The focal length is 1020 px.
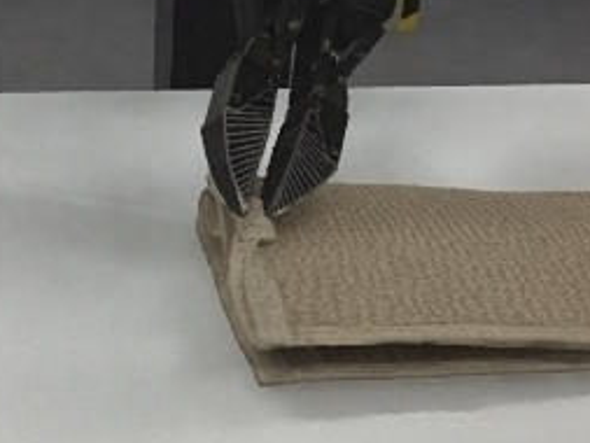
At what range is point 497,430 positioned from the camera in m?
0.441

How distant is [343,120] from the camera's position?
53.8 centimetres

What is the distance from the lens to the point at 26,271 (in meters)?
0.525

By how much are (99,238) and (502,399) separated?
0.238m

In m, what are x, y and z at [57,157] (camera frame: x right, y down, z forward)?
(-0.157, -0.042, 0.664)

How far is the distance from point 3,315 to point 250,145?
0.481 feet

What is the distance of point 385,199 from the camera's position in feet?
1.859

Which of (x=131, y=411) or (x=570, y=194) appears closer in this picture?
(x=131, y=411)

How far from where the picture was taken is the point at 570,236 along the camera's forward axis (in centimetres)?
57.0

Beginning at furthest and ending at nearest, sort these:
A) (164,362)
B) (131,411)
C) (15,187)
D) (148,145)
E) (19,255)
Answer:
(148,145) → (15,187) → (19,255) → (164,362) → (131,411)

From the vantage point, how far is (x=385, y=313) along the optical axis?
18.14 inches

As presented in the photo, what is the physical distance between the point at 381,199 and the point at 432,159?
16.3cm

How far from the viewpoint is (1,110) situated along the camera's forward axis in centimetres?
73.3

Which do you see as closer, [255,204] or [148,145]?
[255,204]

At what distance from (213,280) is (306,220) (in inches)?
2.31

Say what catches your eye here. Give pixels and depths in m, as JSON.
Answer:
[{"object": "long brown towel", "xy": [483, 297], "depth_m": 0.491}]

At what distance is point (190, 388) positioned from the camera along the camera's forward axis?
44.6 centimetres

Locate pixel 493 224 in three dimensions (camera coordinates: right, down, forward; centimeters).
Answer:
(10.8, 0.2, 56.4)
